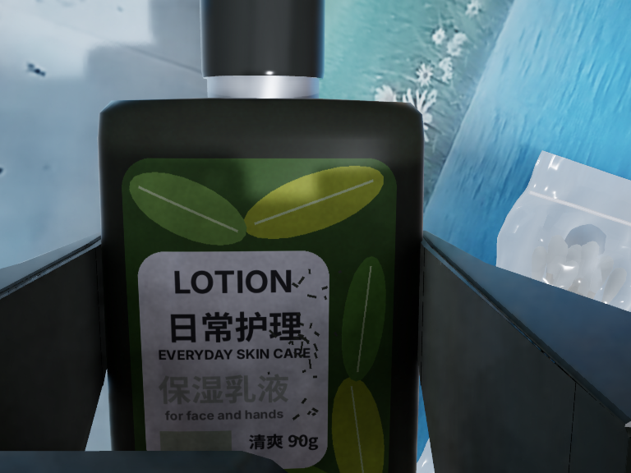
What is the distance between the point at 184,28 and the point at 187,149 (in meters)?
0.09

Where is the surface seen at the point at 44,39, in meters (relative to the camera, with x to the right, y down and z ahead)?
(-0.076, -0.056, 0.179)

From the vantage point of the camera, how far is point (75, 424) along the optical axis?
3.95 inches

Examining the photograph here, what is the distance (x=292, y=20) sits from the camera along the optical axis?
0.10 metres

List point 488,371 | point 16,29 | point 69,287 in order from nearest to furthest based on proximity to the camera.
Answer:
point 488,371 < point 69,287 < point 16,29

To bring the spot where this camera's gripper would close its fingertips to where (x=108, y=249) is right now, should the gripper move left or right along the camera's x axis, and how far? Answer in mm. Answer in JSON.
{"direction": "left", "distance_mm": 25}

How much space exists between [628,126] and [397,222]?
0.12 m

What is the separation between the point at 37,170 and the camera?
186 mm

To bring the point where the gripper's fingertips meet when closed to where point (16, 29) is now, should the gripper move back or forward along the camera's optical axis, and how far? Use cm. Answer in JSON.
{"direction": "forward", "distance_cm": 5.5}

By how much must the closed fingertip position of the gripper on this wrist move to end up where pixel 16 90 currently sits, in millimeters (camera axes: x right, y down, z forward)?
(-76, -54, 59)

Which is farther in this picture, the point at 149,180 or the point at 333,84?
the point at 333,84

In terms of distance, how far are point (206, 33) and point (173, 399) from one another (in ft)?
0.20

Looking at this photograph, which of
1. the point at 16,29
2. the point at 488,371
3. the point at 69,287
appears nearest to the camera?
the point at 488,371

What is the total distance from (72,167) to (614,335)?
6.41 inches

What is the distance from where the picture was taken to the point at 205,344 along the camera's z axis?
107 millimetres

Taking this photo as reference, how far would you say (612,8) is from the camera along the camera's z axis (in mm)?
186

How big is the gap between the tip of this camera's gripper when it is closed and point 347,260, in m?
0.02

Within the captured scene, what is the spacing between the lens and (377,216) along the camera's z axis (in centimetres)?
10.5

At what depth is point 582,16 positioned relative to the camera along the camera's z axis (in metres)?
0.19

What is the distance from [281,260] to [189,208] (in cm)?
1.7

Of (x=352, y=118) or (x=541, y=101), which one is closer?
(x=352, y=118)

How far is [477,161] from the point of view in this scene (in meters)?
0.19

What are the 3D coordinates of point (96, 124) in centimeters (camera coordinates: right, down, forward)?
(-6.4, -3.3, 18.5)

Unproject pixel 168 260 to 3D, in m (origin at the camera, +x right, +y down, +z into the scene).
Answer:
(-0.024, 0.004, 0.104)

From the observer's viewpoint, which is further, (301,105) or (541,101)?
(541,101)

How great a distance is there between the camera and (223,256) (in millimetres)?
104
